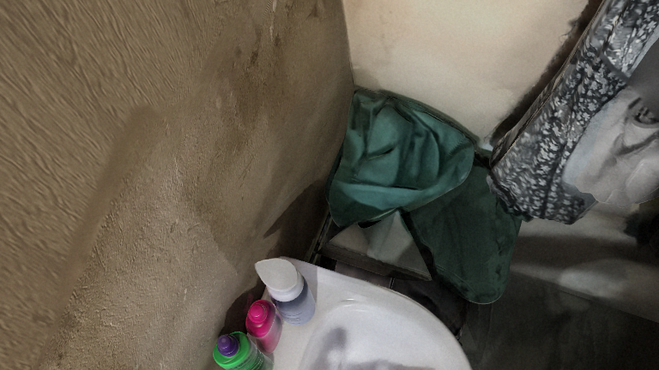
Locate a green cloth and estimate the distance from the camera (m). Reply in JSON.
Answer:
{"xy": [396, 151], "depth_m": 1.288}

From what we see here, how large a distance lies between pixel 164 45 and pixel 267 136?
1.154 ft

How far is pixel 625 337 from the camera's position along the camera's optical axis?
1951mm

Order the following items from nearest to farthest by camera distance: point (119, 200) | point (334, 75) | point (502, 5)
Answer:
1. point (119, 200)
2. point (502, 5)
3. point (334, 75)

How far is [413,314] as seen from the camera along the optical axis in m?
1.183

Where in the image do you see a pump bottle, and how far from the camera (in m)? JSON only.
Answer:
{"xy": [292, 290], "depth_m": 1.038}

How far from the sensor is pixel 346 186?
1285 millimetres

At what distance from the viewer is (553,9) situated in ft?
3.114

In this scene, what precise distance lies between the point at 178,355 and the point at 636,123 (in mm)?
618

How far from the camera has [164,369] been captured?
2.909 feet

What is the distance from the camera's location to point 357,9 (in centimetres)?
111.8

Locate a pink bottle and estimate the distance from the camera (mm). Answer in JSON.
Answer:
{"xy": [265, 334], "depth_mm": 1050}

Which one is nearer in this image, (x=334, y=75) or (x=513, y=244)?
(x=334, y=75)

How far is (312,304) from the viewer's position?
1.153 meters

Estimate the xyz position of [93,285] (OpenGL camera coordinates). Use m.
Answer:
(-0.207, -0.089, -0.655)

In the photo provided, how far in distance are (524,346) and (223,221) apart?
128.6cm

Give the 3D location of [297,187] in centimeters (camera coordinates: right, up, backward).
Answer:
(-5.2, -0.5, -121.1)

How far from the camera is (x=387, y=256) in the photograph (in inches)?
50.43

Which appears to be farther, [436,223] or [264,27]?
[436,223]

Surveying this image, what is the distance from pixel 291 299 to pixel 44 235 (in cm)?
53.0
